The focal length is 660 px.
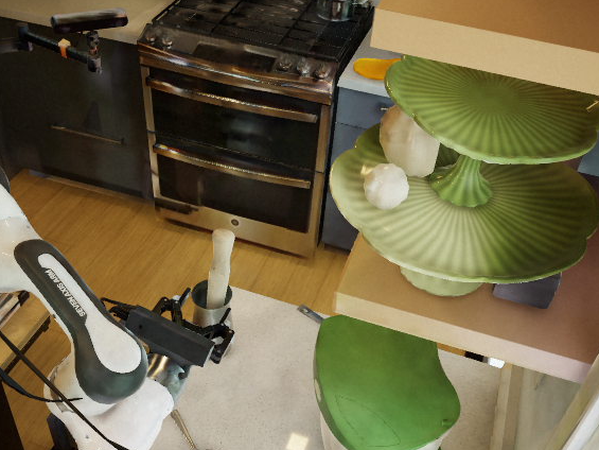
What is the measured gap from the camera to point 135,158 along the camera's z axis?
9.442 ft

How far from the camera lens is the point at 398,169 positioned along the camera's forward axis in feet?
2.38

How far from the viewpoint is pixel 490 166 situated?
0.81 m

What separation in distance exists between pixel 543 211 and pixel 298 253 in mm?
2112

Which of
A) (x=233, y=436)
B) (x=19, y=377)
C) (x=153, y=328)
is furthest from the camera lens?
(x=19, y=377)

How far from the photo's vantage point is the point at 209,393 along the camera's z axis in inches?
51.01

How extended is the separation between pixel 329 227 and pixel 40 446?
136.6 cm

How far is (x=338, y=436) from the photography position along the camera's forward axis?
1013mm

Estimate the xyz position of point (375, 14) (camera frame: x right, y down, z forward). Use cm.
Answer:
(6.6, -18.2, 57.5)

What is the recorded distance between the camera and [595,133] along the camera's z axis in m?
0.65

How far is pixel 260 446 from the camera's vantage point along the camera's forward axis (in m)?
1.22

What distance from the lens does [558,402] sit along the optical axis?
2.979 ft

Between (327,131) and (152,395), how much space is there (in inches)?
63.13

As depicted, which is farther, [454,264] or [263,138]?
[263,138]

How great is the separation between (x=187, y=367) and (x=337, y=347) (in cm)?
25.6

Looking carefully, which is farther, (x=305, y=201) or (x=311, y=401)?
(x=305, y=201)

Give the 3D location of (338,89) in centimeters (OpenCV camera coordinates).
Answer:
(14.4, -49.6, 243.5)
